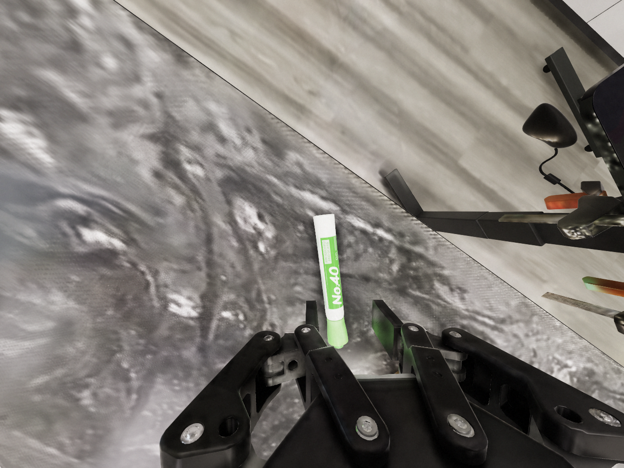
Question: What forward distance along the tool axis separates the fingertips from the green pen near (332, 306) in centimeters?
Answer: 2.9cm.

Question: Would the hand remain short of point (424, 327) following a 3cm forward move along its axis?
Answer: Yes.

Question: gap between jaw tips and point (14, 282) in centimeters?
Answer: 28.1cm.

